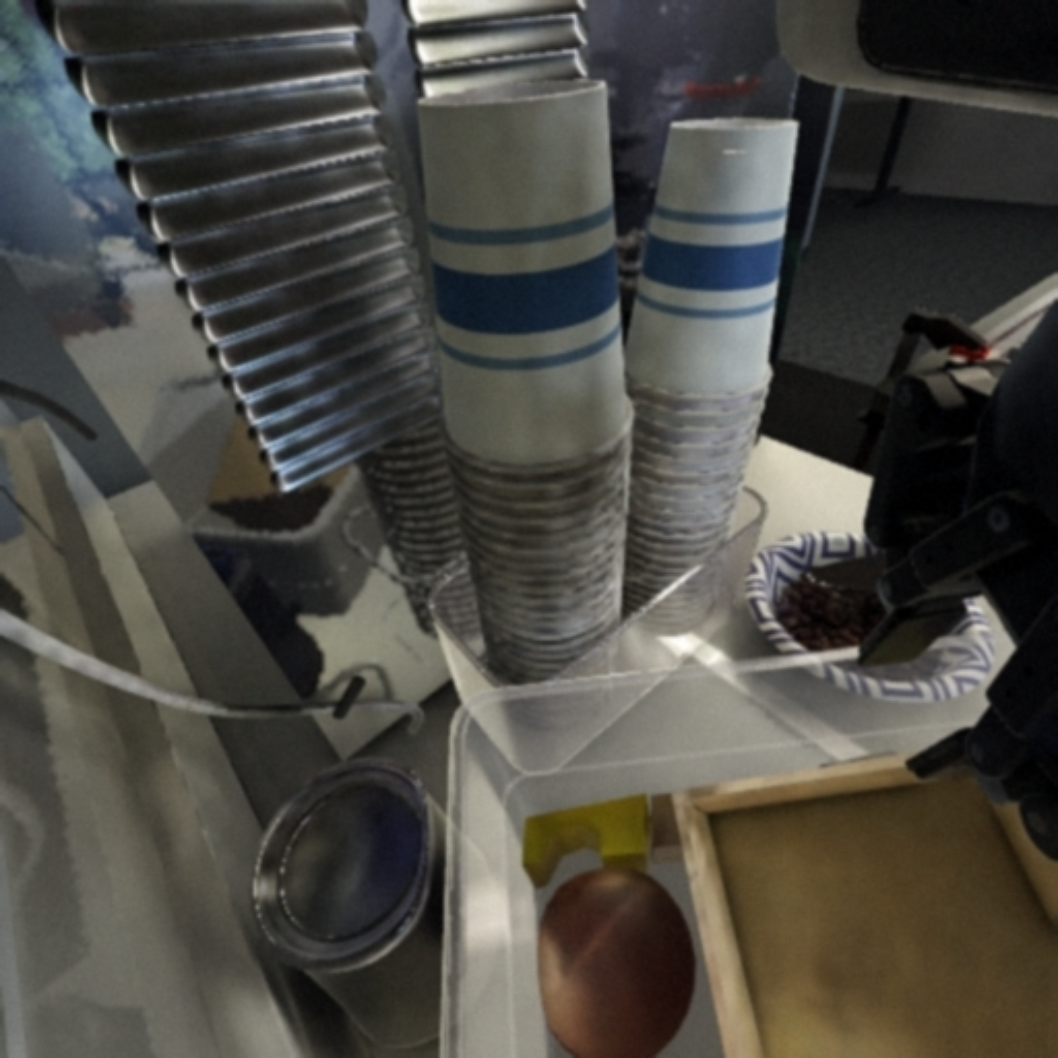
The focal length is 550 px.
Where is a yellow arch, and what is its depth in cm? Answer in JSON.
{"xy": [616, 846], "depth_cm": 28.7}
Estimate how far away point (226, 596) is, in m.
0.495
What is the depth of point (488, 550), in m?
0.263
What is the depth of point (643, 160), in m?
0.306
